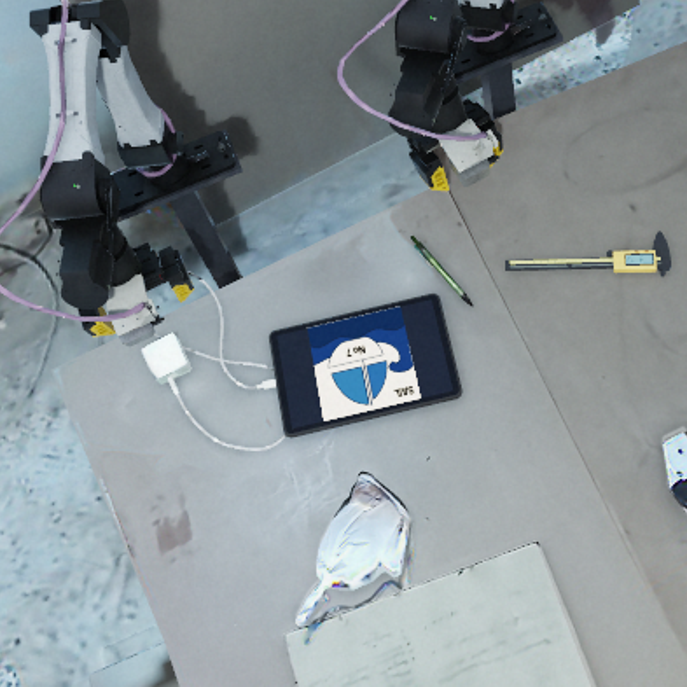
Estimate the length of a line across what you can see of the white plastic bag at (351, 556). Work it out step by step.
Real size ~ 10.9 cm
Edges: (320, 546), (401, 572)
Size in the image = sqrt((401 - 320)**2 + (572 - 546)**2) = 85 px
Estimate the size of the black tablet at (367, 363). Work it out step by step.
Real size ~ 24.9 cm
Edges: (276, 385), (450, 344)
Size in the image = sqrt((450 - 276)**2 + (385 - 344)**2) = 179 px
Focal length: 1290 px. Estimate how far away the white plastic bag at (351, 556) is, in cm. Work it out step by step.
Distance = focal length * real size / size in the image = 1290 * 10.9 / 85 = 165.4 cm
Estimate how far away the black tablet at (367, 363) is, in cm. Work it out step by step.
Distance = focal length * real size / size in the image = 1290 * 24.9 / 179 = 179.4 cm
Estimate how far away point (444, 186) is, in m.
1.751
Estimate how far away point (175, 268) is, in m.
1.686
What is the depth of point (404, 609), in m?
1.630
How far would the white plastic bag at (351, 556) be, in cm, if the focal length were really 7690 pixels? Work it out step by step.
Distance = focal length * real size / size in the image = 7690 * 10.9 / 85 = 986.1 cm
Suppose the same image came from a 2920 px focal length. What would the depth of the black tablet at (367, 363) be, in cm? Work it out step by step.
Distance = focal length * real size / size in the image = 2920 * 24.9 / 179 = 406.2 cm
